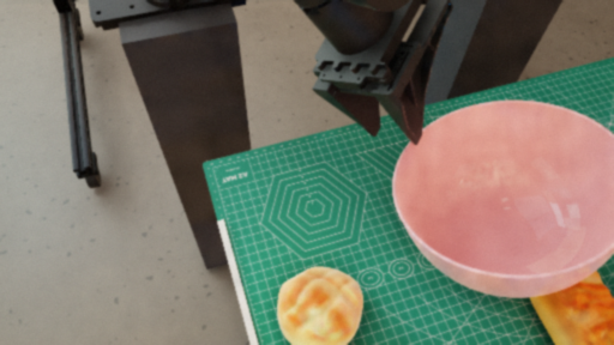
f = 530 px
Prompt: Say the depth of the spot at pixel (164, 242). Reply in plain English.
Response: About 131.3 cm.

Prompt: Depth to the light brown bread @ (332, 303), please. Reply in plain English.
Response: 45.7 cm.

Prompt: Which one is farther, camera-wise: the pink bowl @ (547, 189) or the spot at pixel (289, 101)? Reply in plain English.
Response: The farther one is the spot at pixel (289, 101).

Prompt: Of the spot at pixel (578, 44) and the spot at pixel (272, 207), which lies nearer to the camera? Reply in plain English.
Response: The spot at pixel (272, 207), I think.

